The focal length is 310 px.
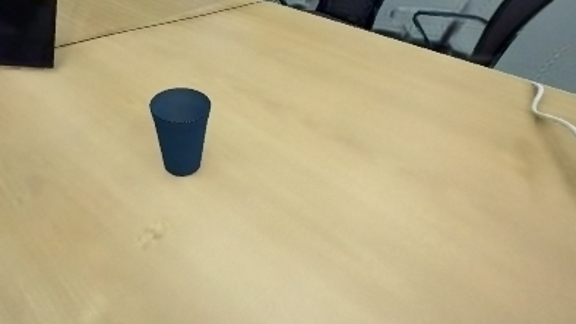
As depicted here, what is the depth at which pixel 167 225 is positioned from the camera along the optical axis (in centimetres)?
40.7

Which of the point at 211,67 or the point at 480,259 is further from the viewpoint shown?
the point at 211,67

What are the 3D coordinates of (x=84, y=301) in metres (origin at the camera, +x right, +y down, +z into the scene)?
(-0.226, 0.153, 0.320)

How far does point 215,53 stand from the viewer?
2.576ft

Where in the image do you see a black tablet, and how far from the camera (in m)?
(24, 32), 0.567 m

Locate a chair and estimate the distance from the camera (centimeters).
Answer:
(527, 16), 130.4 centimeters

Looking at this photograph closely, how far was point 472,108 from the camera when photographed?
0.79 meters

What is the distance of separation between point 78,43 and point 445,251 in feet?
2.92

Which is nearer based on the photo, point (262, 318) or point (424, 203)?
point (262, 318)

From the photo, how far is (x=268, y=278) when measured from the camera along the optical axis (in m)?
0.40

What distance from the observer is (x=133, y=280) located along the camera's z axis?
348 mm

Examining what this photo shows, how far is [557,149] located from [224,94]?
65.1cm

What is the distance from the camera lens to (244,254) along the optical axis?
0.41m

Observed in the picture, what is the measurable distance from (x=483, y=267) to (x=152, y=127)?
52.8 cm

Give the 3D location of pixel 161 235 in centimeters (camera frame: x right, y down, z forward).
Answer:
(-17.0, 9.6, 39.5)

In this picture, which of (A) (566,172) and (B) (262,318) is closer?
(B) (262,318)

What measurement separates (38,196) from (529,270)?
663mm

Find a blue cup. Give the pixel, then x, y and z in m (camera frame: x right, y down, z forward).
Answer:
[168, 114], at (-0.188, -0.074, 0.451)

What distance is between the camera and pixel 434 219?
1.718 ft

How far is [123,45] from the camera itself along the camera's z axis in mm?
730
